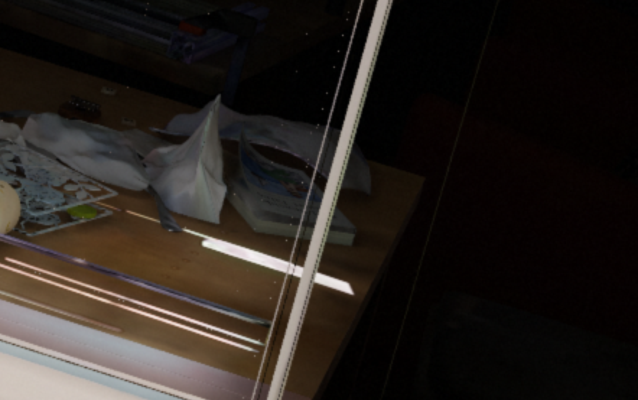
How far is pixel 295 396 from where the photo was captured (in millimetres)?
2145

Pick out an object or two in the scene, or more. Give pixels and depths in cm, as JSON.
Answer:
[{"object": "napkin", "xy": [114, 149], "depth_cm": 263.1}]

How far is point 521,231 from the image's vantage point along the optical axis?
3.64 m

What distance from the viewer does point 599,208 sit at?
3594 mm

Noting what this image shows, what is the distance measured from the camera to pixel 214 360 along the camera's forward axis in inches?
85.39

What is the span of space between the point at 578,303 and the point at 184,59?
2.703ft

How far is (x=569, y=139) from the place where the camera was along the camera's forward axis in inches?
167.77

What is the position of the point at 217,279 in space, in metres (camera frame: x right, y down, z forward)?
(-0.107, 0.084, 2.392)

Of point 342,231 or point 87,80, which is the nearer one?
point 342,231

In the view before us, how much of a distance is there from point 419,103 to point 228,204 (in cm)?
105.1

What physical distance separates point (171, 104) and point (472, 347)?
1.844 ft

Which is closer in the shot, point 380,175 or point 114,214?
point 114,214

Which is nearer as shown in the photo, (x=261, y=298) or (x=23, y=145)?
(x=261, y=298)

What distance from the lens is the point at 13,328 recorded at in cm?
217.5

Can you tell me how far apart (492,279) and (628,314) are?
0.23m

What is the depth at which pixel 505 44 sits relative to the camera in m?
4.26

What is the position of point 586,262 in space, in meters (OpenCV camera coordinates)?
(0.427, 0.099, 3.618)

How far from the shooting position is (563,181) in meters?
3.60
